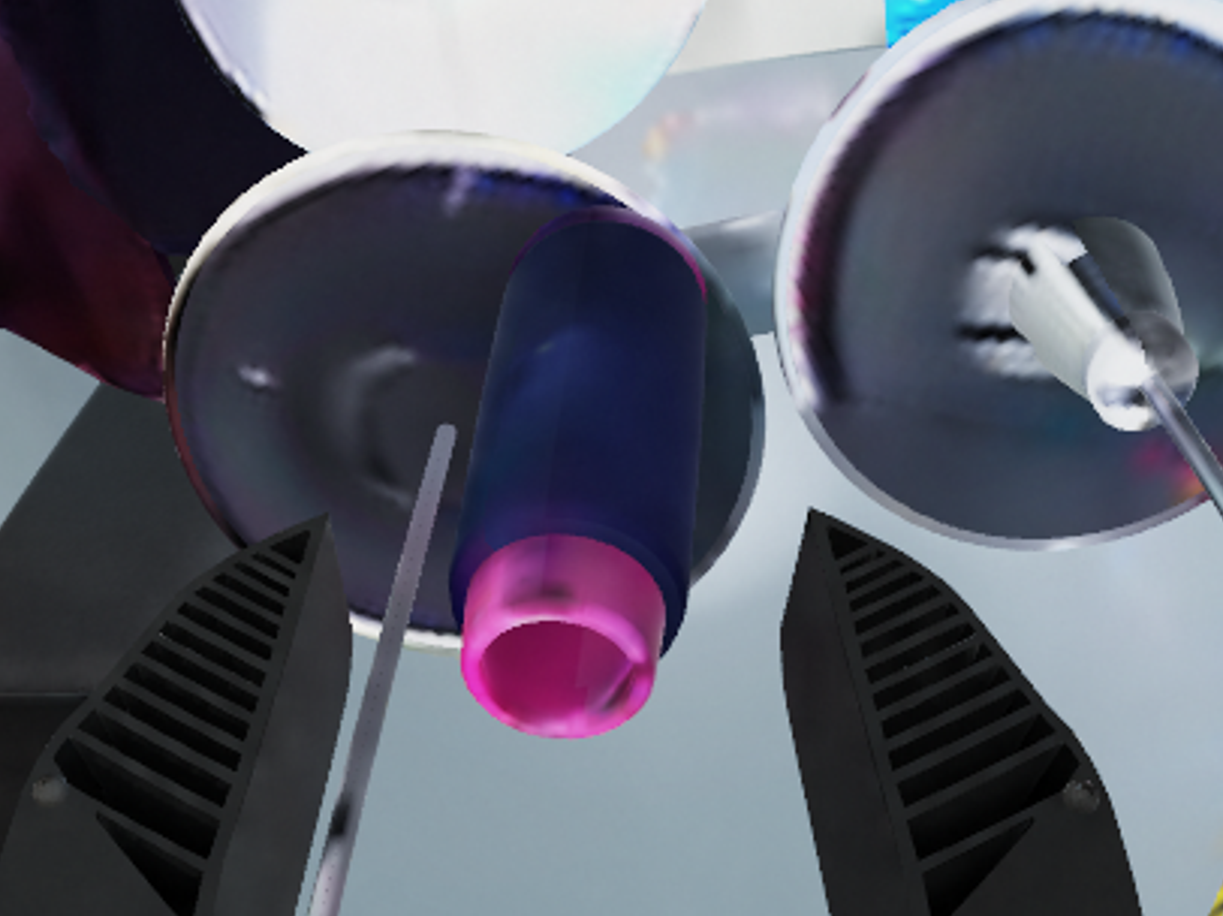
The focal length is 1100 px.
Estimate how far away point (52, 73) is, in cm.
44.3
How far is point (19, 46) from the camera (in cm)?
43.2
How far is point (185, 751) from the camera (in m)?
0.10
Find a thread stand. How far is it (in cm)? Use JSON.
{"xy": [1019, 338], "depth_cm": 21.1}
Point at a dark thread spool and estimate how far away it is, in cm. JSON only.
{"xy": [570, 549], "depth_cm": 12.5}
